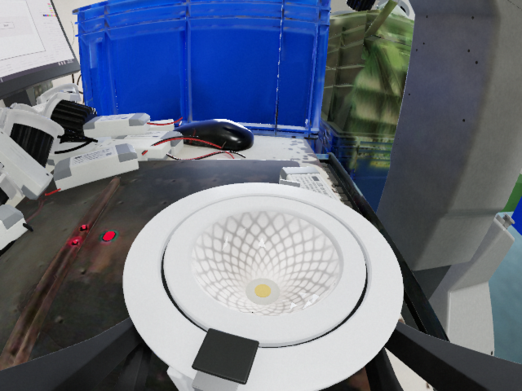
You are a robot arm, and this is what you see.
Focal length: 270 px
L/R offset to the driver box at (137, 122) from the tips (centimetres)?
Left 14.8 cm.
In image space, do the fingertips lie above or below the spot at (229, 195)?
Below.
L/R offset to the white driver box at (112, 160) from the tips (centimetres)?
Left 14.4 cm.
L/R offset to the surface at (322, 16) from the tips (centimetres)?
Right 9.3 cm.
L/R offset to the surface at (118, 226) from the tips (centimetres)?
Left 10.5 cm.
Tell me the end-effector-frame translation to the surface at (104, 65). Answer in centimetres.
Left 24.0 cm / up 17.5 cm / forward 32.1 cm.
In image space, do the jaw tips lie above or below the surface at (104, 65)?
Below.
